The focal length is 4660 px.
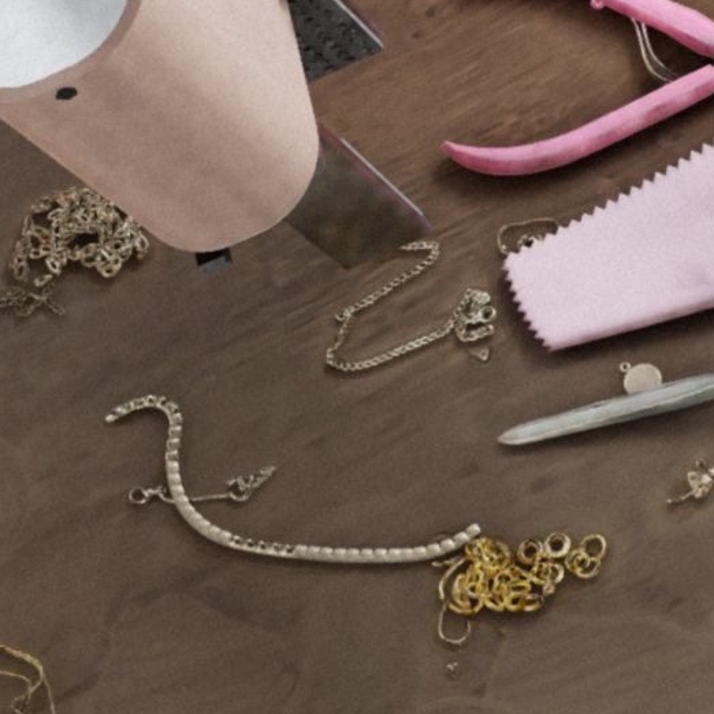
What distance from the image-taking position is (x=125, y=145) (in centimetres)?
105.7

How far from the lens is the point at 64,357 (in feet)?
4.366

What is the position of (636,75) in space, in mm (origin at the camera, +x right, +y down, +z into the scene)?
(79, -80, 1320)

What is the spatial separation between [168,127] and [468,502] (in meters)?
0.250

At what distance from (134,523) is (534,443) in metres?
0.115

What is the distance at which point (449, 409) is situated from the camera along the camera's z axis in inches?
50.80

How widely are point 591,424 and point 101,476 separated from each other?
141 mm

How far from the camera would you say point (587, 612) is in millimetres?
1253

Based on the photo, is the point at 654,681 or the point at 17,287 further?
the point at 17,287

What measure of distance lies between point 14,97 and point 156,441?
0.954 ft

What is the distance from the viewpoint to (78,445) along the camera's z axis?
4.322 feet

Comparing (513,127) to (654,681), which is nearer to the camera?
(654,681)

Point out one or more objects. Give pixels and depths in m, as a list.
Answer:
- rhinestone tennis bracelet (244,546): 1.286 m
- small pink polishing cloth (628,281): 1.286 m

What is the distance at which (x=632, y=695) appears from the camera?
48.78 inches

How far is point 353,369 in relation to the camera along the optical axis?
1302 millimetres

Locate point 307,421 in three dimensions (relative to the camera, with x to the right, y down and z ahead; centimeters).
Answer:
(-1.4, 1.8, 130.1)

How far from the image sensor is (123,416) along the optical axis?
1.316 meters
